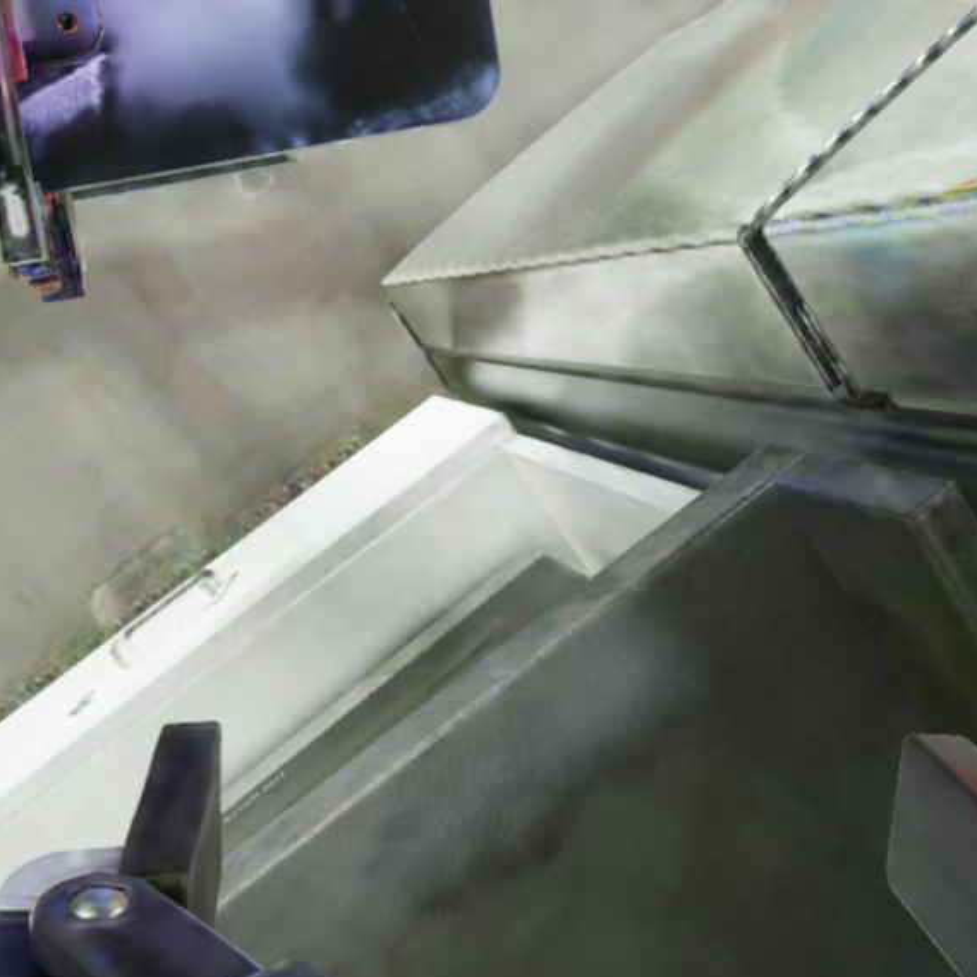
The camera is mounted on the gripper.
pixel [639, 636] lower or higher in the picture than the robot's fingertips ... Higher.
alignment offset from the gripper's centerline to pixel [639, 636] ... 4 inches right; 5 inches down.
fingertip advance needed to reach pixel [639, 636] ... 14 inches.
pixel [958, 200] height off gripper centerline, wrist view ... 3 inches up.
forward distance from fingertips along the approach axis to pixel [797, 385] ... 16 inches.
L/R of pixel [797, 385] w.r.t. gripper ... Right.
